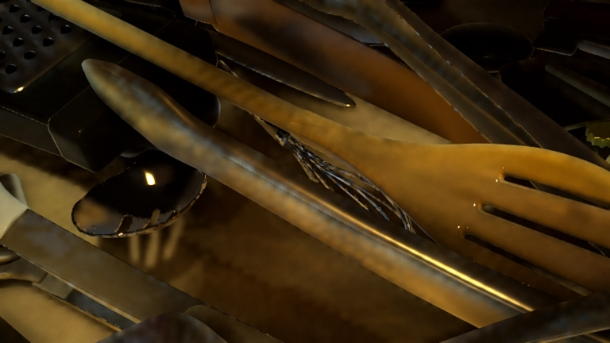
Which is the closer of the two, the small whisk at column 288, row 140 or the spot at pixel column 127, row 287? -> spot at pixel column 127, row 287
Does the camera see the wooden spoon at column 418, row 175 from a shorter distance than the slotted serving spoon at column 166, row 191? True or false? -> true
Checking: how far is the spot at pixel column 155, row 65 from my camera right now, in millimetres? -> 322
